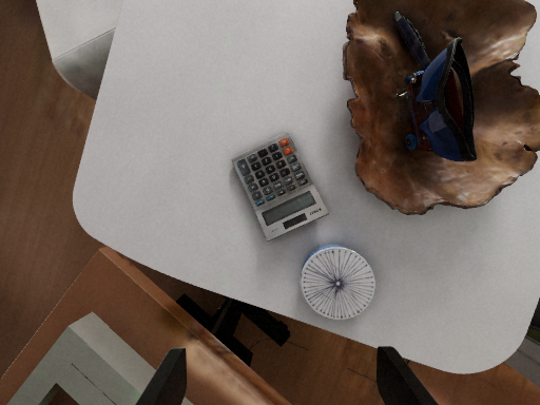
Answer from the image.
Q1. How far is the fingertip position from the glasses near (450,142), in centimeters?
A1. 26.8 centimeters.

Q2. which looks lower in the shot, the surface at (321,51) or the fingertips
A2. The fingertips.

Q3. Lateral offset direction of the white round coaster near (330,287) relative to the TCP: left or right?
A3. Right.

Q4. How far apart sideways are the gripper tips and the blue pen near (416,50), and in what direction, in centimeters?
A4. Right 19.2 centimeters.

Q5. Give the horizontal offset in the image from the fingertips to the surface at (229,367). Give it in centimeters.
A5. Left 6.9 centimeters.

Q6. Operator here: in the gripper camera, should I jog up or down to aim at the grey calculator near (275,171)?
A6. Up.

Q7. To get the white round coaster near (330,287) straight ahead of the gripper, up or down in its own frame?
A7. Down.

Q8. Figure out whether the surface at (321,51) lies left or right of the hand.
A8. Right.

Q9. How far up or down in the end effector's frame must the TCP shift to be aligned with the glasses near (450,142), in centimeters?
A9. Up 13.0 centimeters.

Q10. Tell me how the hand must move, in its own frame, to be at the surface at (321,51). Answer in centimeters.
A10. Right 7.4 centimeters / up 29.1 centimeters / forward 23.3 centimeters.

